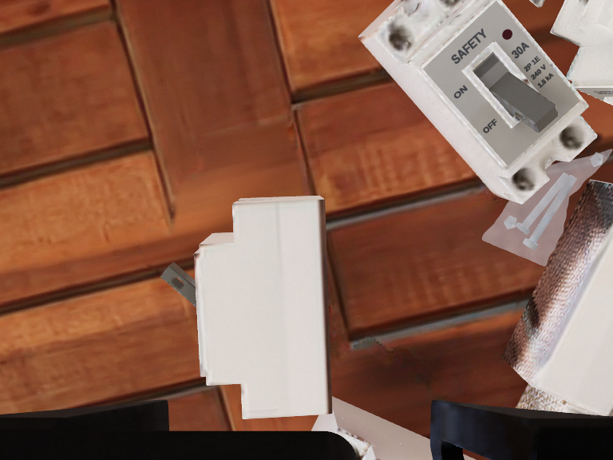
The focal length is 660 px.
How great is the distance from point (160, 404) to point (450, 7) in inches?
6.15

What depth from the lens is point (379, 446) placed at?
24.9cm

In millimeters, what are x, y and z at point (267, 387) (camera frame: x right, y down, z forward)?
(-14, 58, 241)

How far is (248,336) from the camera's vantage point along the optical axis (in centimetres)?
23.8

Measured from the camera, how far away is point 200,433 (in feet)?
0.366

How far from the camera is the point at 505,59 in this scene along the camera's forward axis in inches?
8.22

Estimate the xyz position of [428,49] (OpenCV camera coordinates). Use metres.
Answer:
(0.039, -0.058, 0.212)

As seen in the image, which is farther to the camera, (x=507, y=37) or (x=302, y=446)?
(x=507, y=37)

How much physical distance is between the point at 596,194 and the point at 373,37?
0.106 m

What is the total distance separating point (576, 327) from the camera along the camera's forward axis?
23.9 cm

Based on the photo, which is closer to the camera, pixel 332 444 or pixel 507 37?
pixel 332 444

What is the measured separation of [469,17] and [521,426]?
138 mm

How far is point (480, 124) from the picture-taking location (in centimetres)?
21.3

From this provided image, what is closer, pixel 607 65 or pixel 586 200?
pixel 607 65

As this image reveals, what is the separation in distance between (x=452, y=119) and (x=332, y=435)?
0.137m

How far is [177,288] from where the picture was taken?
24.8 cm

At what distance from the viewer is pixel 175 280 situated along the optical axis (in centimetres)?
25.2
